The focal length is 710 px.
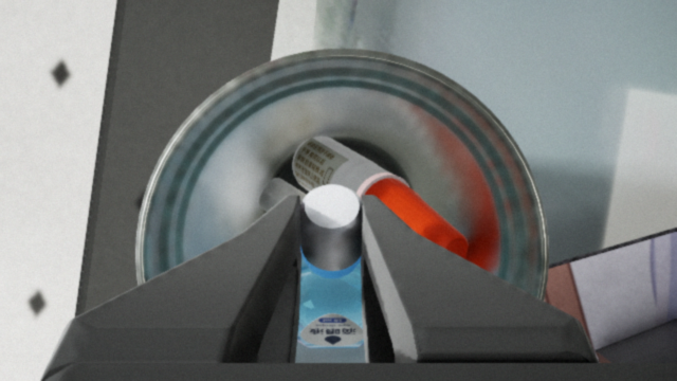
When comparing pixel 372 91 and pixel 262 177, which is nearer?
pixel 372 91

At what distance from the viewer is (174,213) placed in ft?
0.52

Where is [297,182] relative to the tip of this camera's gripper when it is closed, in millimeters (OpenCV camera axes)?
(-14, -9, 114)

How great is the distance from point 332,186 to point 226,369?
0.08m

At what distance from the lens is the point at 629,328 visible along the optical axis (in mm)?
277

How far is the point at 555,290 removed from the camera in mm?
276

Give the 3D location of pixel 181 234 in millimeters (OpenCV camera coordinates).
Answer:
(-36, 10, 164)

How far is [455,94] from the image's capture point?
147 millimetres

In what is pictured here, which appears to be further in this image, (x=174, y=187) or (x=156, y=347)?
(x=174, y=187)

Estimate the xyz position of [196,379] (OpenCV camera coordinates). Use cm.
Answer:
(-1.4, 1.9, 7.0)

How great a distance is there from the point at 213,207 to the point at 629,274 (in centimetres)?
17.4

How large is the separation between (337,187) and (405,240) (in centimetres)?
3.7

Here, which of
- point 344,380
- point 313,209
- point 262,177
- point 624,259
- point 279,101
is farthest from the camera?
point 624,259

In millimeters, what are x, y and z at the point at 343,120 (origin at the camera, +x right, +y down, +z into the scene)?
(1, -22, 219)

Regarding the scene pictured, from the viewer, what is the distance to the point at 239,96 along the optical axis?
153 millimetres

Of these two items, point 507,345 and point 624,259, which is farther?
point 624,259

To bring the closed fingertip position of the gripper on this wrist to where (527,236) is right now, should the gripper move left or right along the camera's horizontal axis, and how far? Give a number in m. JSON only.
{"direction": "right", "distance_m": 0.043}

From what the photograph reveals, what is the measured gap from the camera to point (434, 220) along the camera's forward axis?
196mm

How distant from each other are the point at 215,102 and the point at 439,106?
49 millimetres

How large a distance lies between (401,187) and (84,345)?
0.479 feet

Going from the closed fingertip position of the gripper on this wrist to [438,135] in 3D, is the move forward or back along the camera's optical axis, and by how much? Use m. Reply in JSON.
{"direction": "forward", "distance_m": 0.025}

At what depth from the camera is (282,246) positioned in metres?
0.12

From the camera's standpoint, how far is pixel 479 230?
0.596 feet

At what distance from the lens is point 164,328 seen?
0.247 ft

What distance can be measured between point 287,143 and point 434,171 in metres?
0.05

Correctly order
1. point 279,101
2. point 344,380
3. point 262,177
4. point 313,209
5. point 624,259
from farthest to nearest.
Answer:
1. point 624,259
2. point 262,177
3. point 279,101
4. point 313,209
5. point 344,380

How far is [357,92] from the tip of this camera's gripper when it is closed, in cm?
3.5
